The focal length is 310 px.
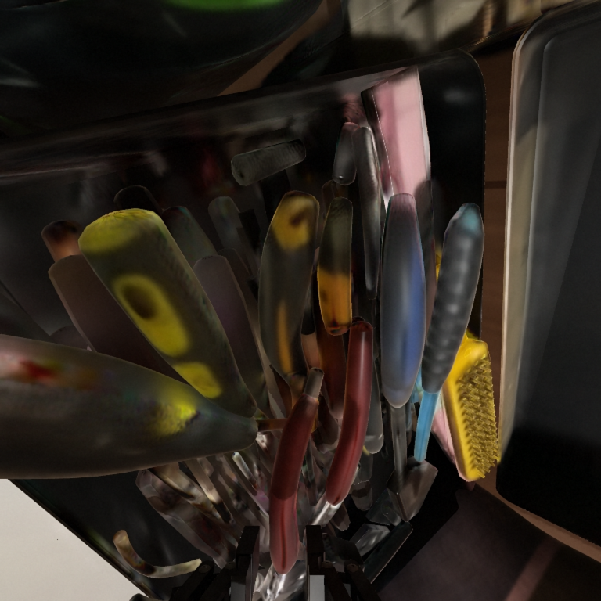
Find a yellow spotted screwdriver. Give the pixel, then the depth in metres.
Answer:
(180,304), 0.081 metres

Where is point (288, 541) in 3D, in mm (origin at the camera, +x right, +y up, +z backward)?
(-6, -122, -154)

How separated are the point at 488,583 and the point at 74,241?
359 millimetres

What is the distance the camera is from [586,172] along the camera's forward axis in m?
0.178

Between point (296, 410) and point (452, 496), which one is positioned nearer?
point (296, 410)

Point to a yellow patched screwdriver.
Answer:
(277, 286)

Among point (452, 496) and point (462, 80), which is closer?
point (462, 80)

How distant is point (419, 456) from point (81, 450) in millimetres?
205

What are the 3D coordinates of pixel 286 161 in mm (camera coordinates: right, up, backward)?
(-6, 60, -133)

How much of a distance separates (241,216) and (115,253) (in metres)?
0.080

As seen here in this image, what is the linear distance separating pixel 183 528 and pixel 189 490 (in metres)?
0.030

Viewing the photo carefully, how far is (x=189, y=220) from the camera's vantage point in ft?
0.436

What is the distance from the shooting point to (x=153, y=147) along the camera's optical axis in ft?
0.460

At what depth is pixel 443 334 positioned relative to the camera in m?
0.149

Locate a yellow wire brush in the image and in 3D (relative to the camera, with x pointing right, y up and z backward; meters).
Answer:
(464, 406), at (0.122, -0.079, -0.227)

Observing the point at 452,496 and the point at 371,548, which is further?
the point at 452,496

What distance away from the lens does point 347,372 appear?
0.455 feet

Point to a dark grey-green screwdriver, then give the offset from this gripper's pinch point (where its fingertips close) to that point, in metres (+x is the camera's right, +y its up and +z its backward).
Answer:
[48, 406], offset (-0.046, 0.096, 0.080)

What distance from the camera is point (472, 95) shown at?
0.152m

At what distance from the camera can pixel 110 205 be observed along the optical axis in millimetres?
153

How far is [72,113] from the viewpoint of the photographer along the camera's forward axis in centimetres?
18.9
